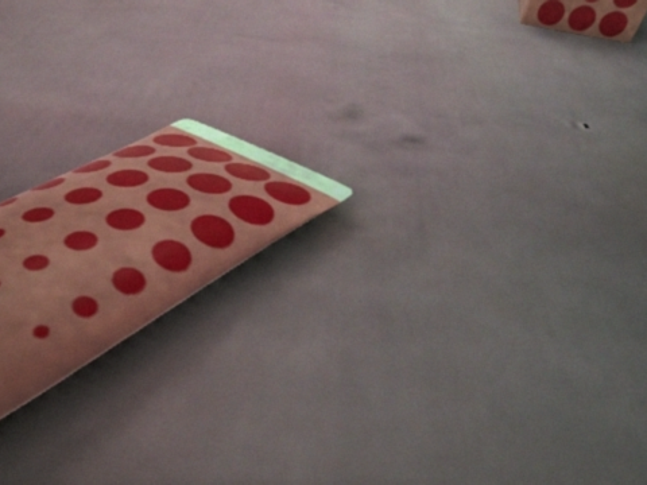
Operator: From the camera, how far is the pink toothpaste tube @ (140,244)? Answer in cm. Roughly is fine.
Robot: 10 centimetres
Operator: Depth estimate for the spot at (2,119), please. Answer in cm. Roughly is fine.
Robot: 14 centimetres
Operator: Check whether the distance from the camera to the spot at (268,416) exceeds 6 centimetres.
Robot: yes
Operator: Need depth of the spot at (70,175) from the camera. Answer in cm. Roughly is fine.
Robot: 11 centimetres
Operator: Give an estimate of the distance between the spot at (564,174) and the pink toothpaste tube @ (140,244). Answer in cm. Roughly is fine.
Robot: 11 centimetres
